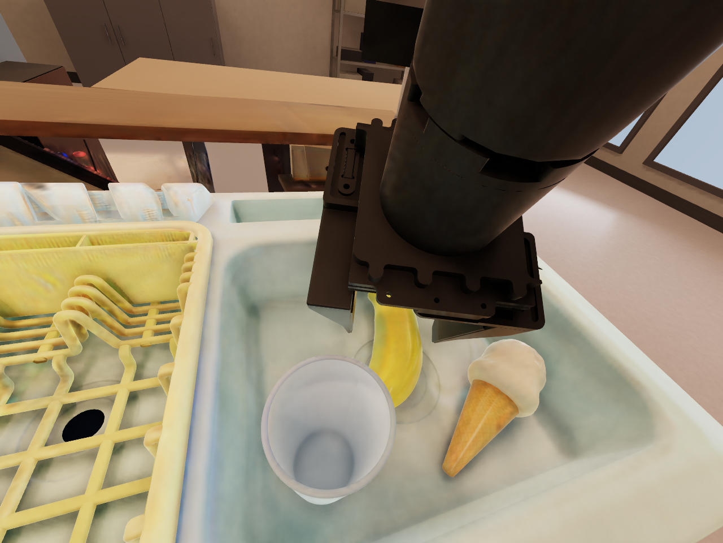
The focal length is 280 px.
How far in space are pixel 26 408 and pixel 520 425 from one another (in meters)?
0.275

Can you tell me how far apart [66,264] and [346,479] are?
0.632 ft

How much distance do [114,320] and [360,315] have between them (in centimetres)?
15.6

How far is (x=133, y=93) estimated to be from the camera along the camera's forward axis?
1.315 ft

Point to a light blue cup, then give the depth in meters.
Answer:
(314, 409), 0.145 meters

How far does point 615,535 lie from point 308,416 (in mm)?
127

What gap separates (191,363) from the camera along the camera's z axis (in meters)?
0.117

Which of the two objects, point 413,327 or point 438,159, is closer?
point 438,159

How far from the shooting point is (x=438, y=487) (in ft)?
0.494

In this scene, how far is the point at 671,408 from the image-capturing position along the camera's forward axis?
13.8 cm

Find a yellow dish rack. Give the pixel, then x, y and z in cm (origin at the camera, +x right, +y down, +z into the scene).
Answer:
(76, 278), at (-16.4, 0.4, 16.2)

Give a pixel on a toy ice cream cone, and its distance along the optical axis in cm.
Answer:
(501, 397), 16.0 cm

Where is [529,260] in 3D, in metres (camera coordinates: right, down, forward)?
(0.085, -0.006, 0.142)

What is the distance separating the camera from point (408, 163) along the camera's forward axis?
8.7cm

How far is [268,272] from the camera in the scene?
20.7cm

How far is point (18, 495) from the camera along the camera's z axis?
0.390ft

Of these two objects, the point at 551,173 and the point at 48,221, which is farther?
the point at 48,221

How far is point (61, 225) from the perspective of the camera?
0.166 m

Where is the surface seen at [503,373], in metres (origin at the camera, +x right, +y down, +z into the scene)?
(0.082, 0.058, 0.162)

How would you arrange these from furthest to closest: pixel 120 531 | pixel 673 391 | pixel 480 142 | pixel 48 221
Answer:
pixel 48 221
pixel 673 391
pixel 120 531
pixel 480 142
